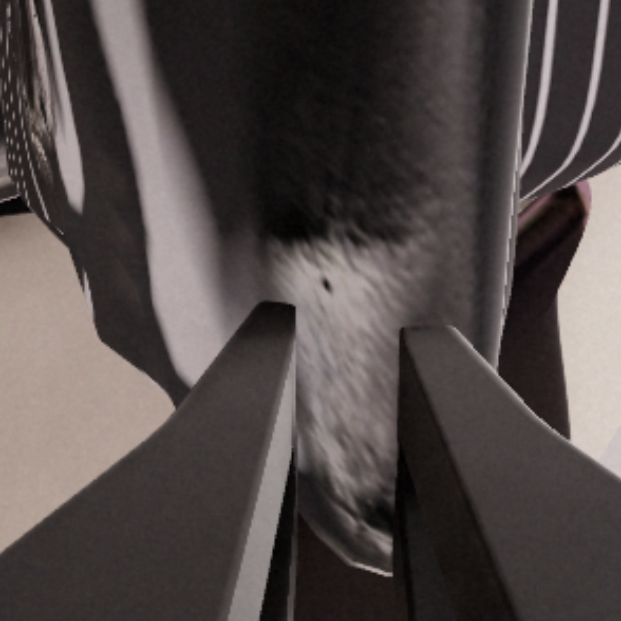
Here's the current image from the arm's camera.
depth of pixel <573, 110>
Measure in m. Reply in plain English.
The camera is 0.241 m from pixel <573, 110>.

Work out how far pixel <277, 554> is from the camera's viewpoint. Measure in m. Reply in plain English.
Roughly 0.101 m from the viewpoint.

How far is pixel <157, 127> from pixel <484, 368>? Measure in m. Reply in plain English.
roughly 0.037 m

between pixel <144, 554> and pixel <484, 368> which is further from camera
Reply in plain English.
That's pixel <484, 368>.

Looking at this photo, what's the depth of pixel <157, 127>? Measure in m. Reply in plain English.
It's 0.104 m away.

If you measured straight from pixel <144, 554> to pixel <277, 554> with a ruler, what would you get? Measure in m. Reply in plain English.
Approximately 0.041 m.

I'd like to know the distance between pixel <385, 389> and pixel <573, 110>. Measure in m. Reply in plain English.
approx 0.154 m

